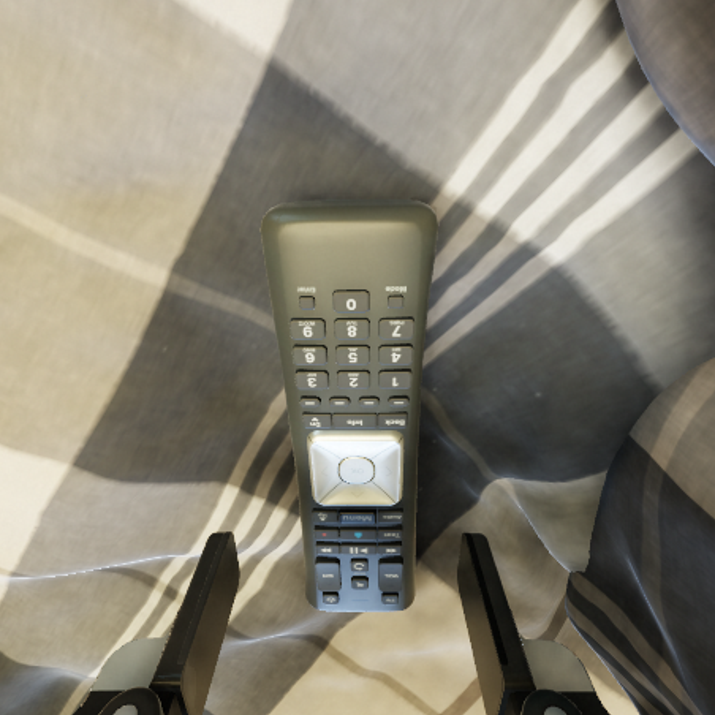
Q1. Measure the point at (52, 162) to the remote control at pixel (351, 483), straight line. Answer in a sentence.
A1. My estimate is 5.5 in.

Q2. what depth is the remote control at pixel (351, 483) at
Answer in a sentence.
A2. It's about 6.1 in away.

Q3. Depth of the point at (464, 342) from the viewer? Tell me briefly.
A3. Somewhere near 5.9 in.

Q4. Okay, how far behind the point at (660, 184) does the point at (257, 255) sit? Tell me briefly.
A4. 2.0 in more distance.

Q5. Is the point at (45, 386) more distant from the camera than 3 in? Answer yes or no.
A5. yes

